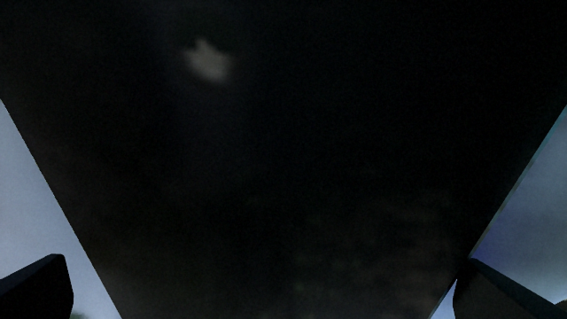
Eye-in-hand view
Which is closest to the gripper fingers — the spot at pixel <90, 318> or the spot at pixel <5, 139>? The spot at pixel <5, 139>.
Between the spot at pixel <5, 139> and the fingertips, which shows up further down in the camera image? The fingertips.
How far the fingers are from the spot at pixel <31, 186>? Approximately 0.06 meters.
